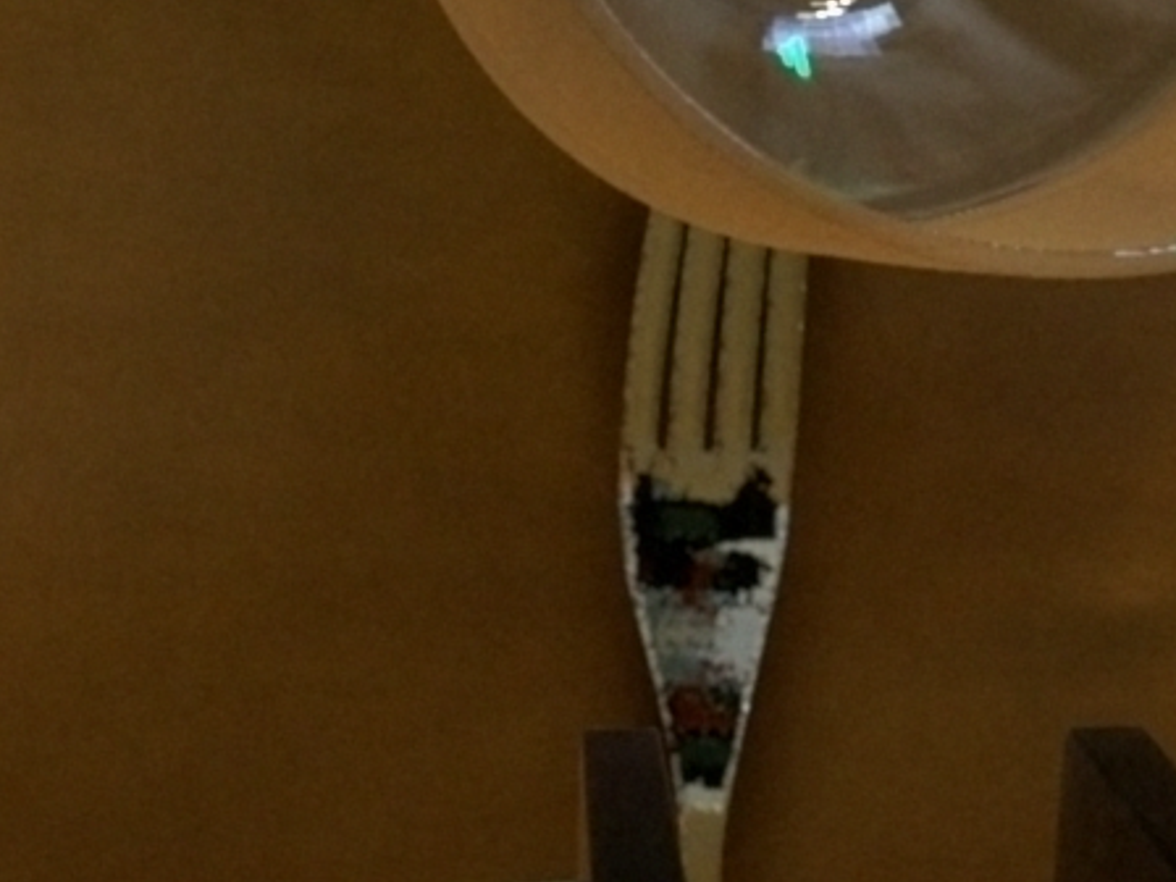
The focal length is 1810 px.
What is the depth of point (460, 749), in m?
0.234
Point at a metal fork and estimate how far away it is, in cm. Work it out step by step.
Pixel: (696, 500)
Endpoints: (630, 591), (774, 602)
Span in pixels = √((774 − 630)² + (602 − 591)²) = 144 px
Real span ≈ 1.8 cm
Depth = focal length × real span / span in pixels = 1810 × 1.8 / 144 = 22.6 cm
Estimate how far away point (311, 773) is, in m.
0.233
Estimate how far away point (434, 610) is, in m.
0.229
